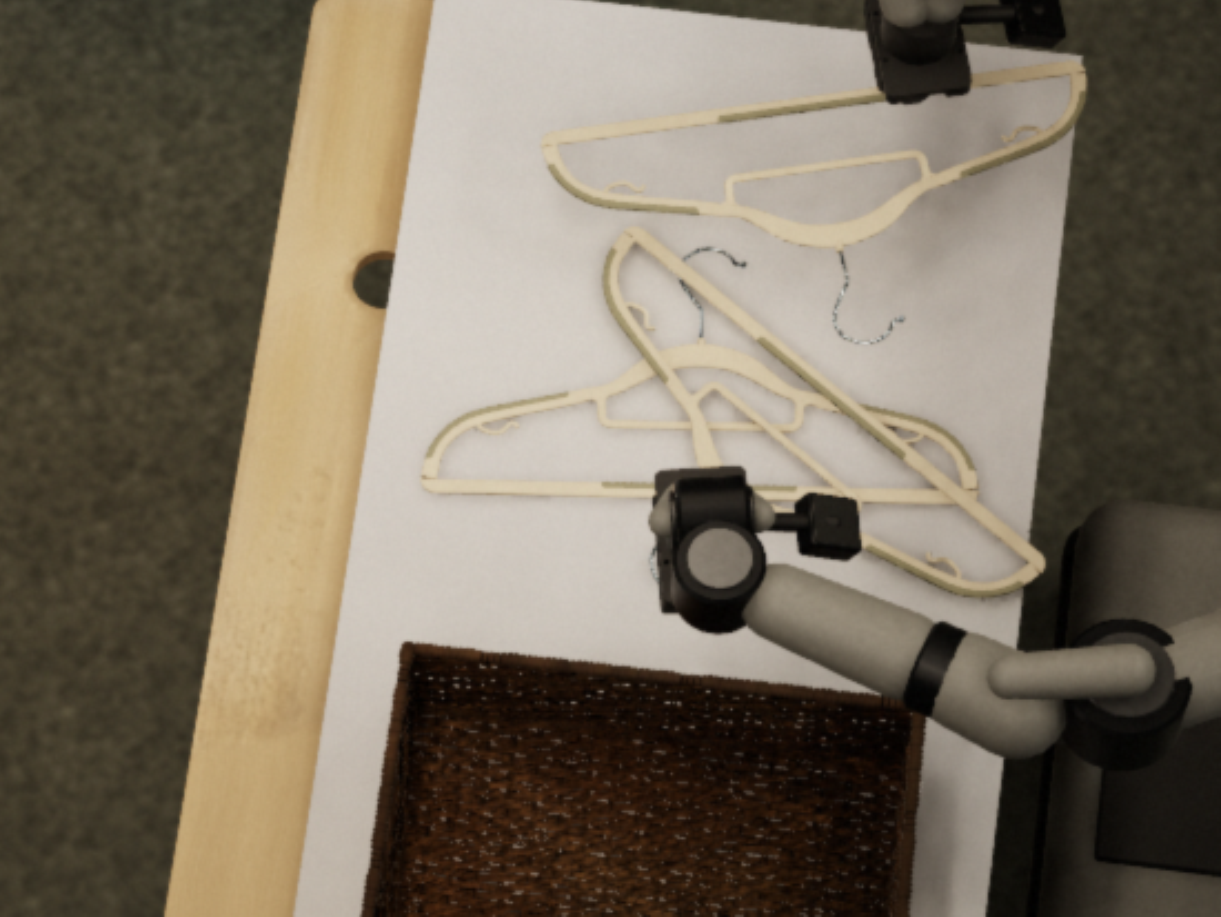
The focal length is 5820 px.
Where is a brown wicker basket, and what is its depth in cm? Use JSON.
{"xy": [624, 720], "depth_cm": 430.2}
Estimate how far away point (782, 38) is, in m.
4.564
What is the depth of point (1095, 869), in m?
4.743
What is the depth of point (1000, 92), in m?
4.540
